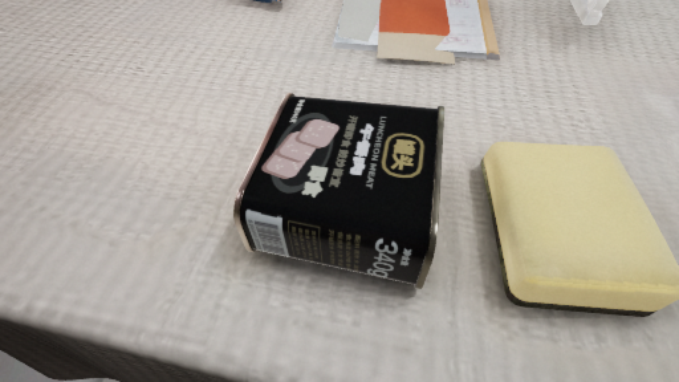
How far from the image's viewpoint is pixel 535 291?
161mm

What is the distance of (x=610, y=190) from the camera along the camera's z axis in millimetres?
185

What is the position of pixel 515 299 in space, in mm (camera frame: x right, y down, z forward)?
(82, 51, 173)

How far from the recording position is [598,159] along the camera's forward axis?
200 millimetres

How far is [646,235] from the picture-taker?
167 mm

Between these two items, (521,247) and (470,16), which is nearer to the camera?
(521,247)

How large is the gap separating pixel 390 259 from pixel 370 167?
0.043m

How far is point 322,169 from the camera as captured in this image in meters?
0.173

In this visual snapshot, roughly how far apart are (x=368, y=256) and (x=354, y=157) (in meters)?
0.048

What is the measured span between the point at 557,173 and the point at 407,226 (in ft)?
0.324

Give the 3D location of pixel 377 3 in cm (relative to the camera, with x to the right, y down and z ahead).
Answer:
(3.7, -18.4, 36.3)

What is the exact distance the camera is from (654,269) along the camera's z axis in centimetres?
15.7

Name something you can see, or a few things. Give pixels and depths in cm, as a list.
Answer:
- black container [307, 178]: 17.0 cm
- notebook [472, 27]: 33.5 cm
- yellow sponge [549, 195]: 18.4 cm

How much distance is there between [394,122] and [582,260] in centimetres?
10.6

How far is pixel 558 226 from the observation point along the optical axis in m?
0.172

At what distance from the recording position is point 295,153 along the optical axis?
18.0 cm

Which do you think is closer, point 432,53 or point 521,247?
point 521,247

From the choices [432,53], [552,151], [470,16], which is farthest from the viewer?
[470,16]
